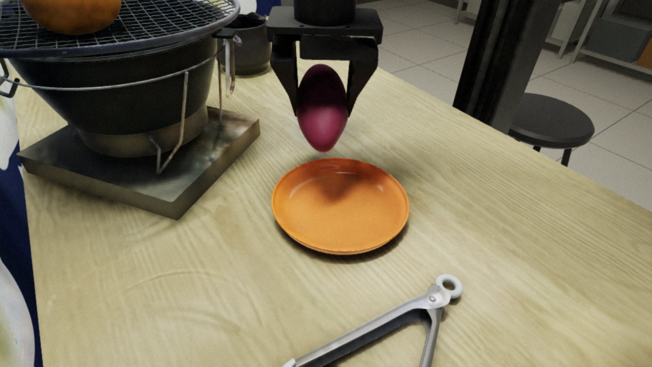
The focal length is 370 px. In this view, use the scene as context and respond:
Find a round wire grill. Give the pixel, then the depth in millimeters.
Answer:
(177,37), 310 millimeters

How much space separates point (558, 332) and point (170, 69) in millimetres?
421

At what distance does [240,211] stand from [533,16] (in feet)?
2.001

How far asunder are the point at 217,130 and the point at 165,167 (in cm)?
9.2

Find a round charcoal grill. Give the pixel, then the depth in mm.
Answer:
[85, 93], 337 mm

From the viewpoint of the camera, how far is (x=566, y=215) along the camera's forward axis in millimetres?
426

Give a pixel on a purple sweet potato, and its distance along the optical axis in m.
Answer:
(329, 106), 0.369 m

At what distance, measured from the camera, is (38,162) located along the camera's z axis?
1.399 ft

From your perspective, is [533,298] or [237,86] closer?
[533,298]

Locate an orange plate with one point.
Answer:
(346, 204)

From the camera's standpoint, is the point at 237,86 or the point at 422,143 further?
the point at 237,86

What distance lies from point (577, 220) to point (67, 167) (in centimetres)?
58.2

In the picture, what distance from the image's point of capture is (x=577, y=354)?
0.983 ft

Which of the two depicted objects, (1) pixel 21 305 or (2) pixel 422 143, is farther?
(2) pixel 422 143

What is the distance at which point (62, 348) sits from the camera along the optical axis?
11.39 inches

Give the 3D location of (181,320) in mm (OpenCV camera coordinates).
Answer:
(-122, 115, 311)

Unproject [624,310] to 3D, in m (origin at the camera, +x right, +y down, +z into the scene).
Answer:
(0.269, 0.114, 0.332)

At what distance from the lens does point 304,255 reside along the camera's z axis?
1.208ft

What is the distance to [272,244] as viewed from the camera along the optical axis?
378mm

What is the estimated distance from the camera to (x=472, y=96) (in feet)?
2.534

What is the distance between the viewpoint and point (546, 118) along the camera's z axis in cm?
118.1
